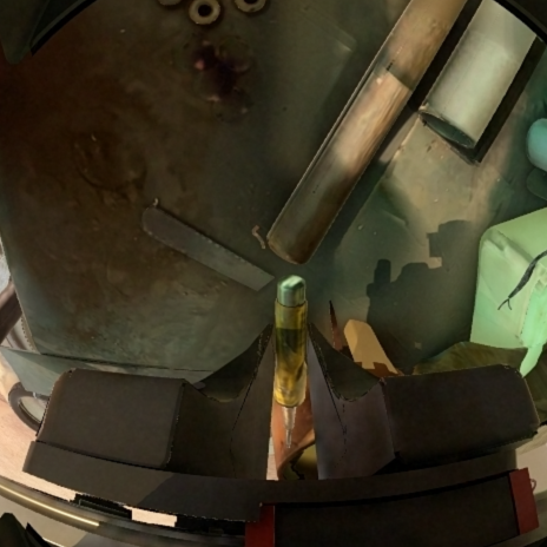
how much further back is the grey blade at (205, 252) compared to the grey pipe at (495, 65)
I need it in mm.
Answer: 109mm
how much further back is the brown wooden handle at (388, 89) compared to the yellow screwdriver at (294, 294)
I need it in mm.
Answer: 44mm
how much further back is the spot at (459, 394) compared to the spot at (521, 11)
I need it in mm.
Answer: 24mm
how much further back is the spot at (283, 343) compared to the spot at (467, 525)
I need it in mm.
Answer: 118mm
